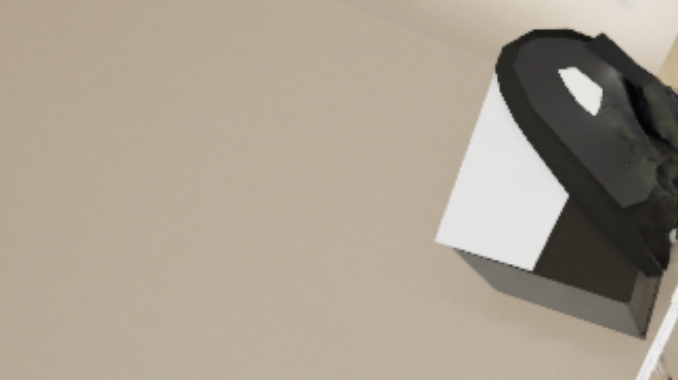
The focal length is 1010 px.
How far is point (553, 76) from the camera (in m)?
2.091
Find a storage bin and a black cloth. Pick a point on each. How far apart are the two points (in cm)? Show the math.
Storage bin: pixel (521, 204), depth ~ 206.2 cm
Black cloth: pixel (639, 198), depth ~ 193.2 cm
Difference in the image plane ~ 21.1 cm
Depth difference = 206.2 - 193.2 = 13.0 cm
Total distance = sqrt(difference in the image plane**2 + depth difference**2) = sqrt(21.1**2 + 13.0**2) = 24.8 cm
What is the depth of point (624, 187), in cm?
194.9
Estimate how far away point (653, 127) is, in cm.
197.4
